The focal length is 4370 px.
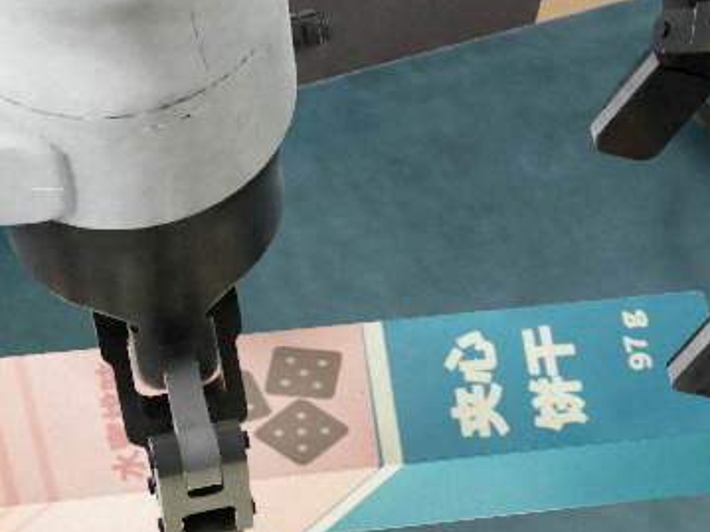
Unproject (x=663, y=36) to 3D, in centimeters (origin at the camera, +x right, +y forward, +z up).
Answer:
(8.8, 124.2, 6.5)

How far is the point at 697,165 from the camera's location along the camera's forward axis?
155.7cm

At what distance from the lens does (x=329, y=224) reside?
151.4 centimetres

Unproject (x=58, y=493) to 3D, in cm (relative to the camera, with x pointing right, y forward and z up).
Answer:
(-8.3, 122.4, -6.3)

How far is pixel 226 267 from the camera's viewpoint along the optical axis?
114.3cm

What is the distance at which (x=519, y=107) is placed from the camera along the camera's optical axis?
1.562 metres

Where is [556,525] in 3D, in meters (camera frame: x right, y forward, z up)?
(0.067, 1.447, -0.086)

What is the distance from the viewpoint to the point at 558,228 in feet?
5.015

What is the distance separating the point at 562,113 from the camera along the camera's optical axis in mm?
1563

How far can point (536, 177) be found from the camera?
5.060ft

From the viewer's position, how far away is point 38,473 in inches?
48.33

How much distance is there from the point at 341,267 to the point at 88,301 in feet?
1.191

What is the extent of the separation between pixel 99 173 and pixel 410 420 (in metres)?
0.200

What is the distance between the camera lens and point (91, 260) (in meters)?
1.129

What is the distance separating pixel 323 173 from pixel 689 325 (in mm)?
262
